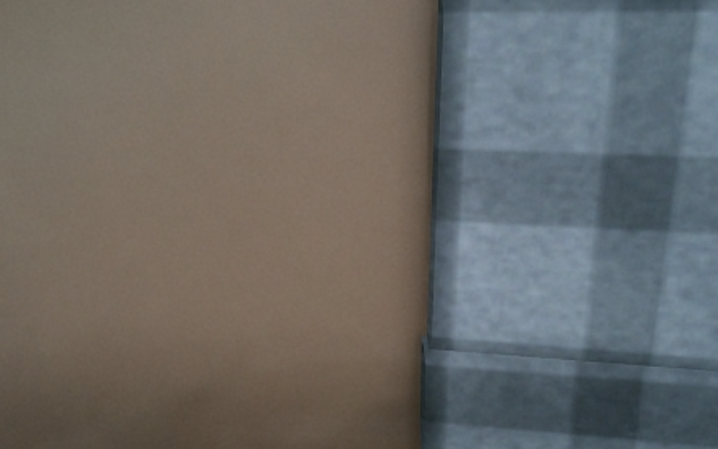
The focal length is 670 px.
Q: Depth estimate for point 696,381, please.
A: About 13.7 cm.
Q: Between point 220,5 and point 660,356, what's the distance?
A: About 11.5 cm.
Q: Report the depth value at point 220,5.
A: About 13.9 cm.
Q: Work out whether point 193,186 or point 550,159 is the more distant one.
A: Point 193,186.
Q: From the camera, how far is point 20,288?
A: About 16.6 cm.
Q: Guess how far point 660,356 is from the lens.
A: About 13.7 cm.
